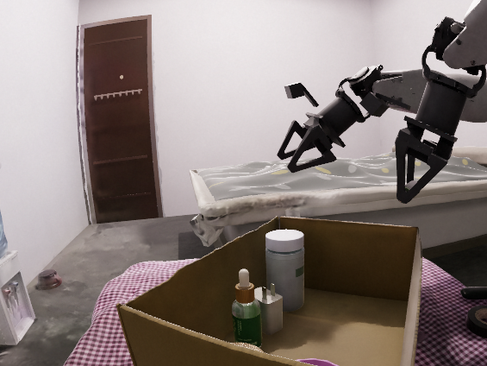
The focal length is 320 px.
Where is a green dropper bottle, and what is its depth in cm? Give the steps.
Location: (245, 331)
Edges: (232, 324), (260, 323)
Size in pixels = sqrt((260 - 232)^2 + (324 - 323)^2) = 28 px
Physical size ≈ 3.0 cm
Depth = focal length * physical size / size in pixels = 320 * 3.0 / 28 = 34.3 cm
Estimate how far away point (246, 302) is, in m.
0.31
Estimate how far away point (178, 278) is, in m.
0.28
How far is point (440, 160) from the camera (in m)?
0.31
